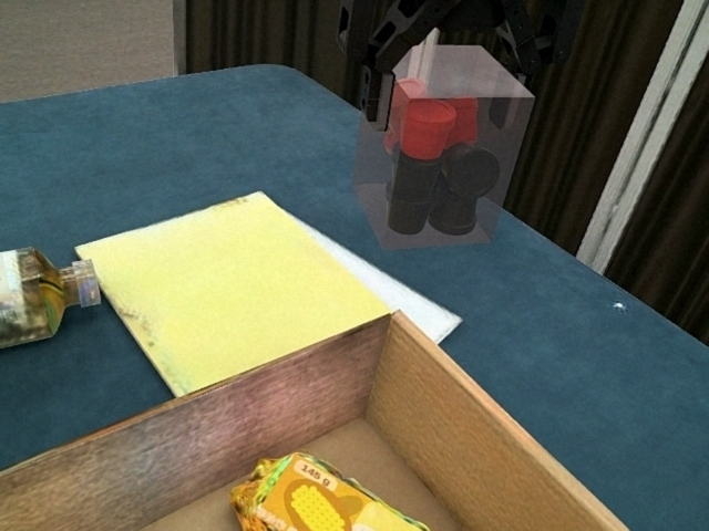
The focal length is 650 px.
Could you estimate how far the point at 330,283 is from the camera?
64.0 cm

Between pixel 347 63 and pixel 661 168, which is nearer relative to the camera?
pixel 661 168

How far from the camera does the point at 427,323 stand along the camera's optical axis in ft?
2.034

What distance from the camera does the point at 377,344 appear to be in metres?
0.469

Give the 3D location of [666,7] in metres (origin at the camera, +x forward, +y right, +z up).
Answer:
(0.869, 0.417, 0.346)

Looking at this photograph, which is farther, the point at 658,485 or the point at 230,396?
the point at 658,485

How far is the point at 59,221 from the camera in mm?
681

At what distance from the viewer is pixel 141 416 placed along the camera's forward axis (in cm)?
36.6

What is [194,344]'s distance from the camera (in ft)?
1.824

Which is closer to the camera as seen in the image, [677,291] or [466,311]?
[466,311]

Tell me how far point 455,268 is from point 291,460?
33.4 centimetres

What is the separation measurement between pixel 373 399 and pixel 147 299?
9.20 inches

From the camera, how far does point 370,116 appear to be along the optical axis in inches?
15.39

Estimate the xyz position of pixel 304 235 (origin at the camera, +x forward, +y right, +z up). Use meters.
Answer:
(0.699, -0.054, 0.033)

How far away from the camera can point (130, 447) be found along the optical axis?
37.3 cm

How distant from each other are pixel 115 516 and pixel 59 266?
0.305 m

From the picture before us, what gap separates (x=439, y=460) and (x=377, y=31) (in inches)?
11.33
